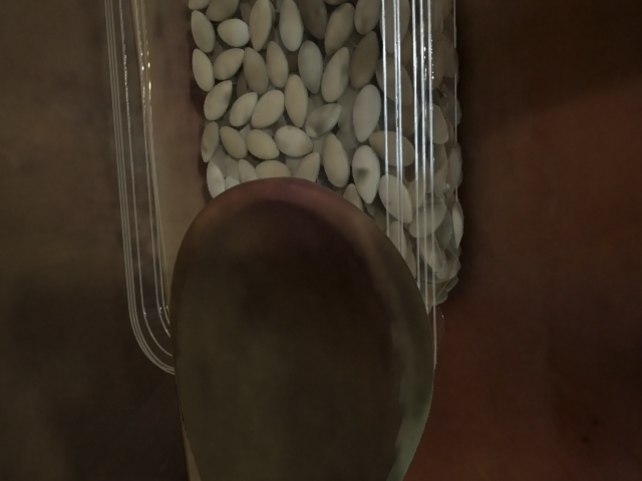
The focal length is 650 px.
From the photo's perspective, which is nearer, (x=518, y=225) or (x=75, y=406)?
(x=518, y=225)

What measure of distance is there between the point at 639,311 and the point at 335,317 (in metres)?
0.13

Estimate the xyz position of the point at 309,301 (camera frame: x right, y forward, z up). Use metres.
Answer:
(-0.002, 0.121, -0.011)

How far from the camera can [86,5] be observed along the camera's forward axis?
0.895 feet

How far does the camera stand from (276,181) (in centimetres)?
11.1

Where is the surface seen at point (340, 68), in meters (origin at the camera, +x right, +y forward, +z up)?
(0.007, 0.219, 0.058)

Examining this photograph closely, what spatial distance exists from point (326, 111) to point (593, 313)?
11.2cm

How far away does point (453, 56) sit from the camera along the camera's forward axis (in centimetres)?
23.2

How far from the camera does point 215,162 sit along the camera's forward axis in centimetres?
27.0

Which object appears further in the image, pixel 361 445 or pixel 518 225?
pixel 518 225

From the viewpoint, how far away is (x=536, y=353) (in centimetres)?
23.1

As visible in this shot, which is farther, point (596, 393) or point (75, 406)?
point (75, 406)

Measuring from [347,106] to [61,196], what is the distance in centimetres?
12.3

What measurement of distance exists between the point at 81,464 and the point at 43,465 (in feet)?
0.05

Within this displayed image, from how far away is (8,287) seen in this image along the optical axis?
24.6 cm

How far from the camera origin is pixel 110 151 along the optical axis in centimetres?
27.8

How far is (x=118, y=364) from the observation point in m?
0.28
